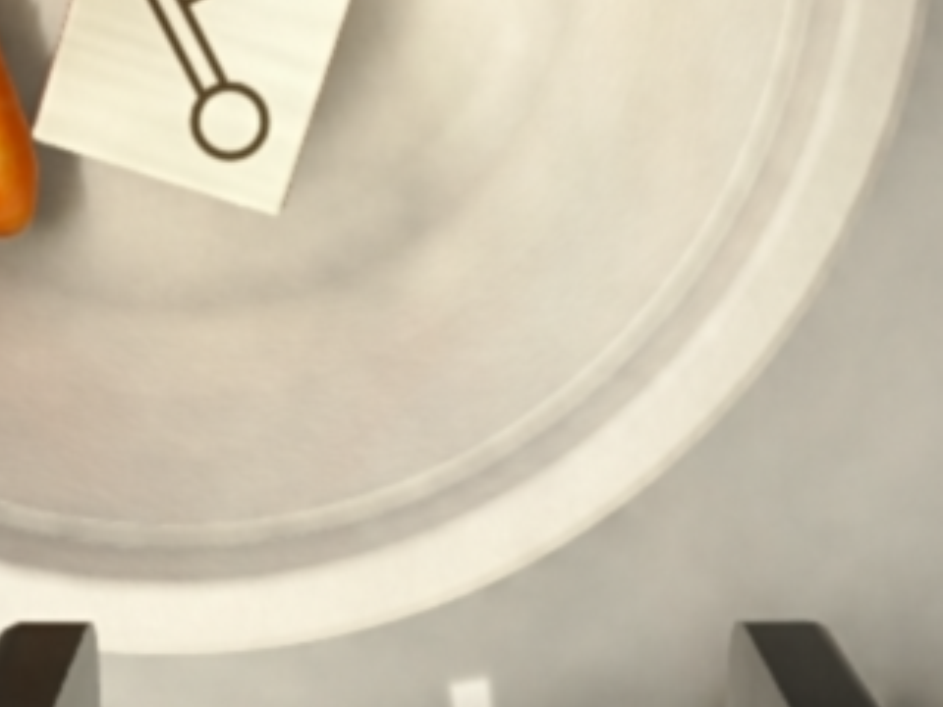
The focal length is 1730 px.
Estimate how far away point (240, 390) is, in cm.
21.9
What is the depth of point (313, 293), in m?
0.232
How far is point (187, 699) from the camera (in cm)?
25.6
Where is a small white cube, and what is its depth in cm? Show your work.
Position in the image: (207, 7)
Opposite edges: (68, 6), (323, 88)
Size in pixels = sqrt((323 - 68)^2 + (88 - 6)^2) = 268 px
Real size ≈ 3.0 cm
Distance = focal length * real size / size in pixels = 1730 * 3.0 / 268 = 19.4 cm
